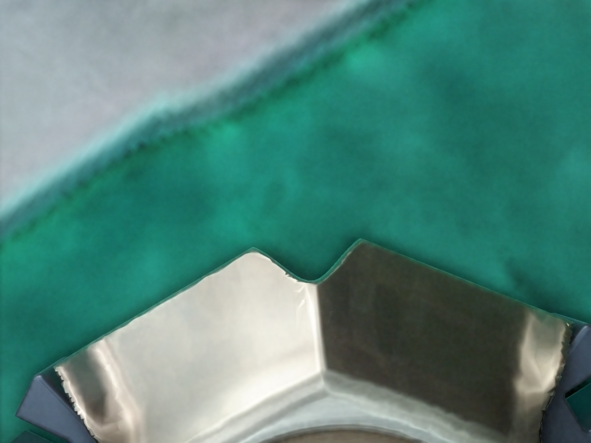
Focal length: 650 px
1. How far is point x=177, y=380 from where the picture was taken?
Roughly 8.0 centimeters from the viewpoint.
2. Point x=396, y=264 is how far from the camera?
The depth is 8.7 centimeters.
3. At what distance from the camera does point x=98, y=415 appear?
Around 7.8 centimeters.
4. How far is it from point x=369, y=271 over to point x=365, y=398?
Around 1.7 centimeters, point to point.
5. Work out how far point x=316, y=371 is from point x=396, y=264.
Around 2.0 centimeters.
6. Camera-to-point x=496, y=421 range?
Estimated at 7.7 centimeters.
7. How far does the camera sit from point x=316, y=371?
It's roughly 7.6 centimeters from the lens.
